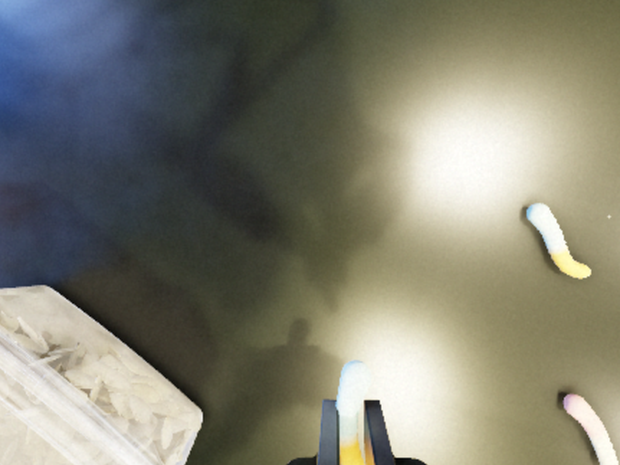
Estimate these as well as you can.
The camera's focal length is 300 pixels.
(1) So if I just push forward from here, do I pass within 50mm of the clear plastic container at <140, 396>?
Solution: no
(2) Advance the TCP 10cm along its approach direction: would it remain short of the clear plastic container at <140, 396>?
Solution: no
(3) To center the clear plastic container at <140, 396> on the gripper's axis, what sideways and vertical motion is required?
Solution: 116mm to the left / 19mm down
